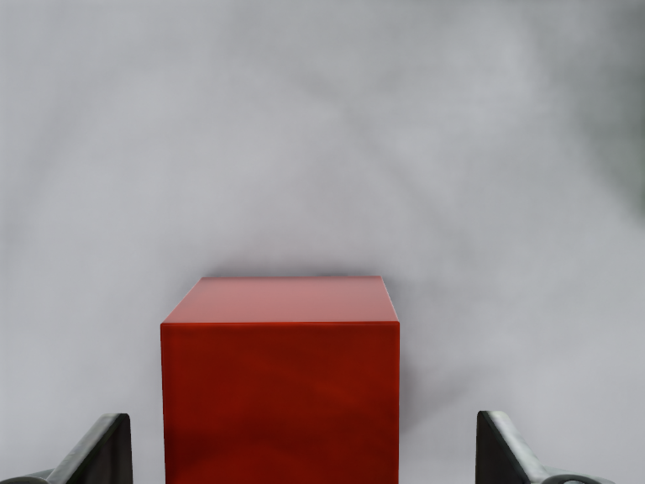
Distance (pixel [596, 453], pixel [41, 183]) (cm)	17
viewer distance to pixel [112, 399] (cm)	21
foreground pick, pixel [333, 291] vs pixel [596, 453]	pixel [333, 291]
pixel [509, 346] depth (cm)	21
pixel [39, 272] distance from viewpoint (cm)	21
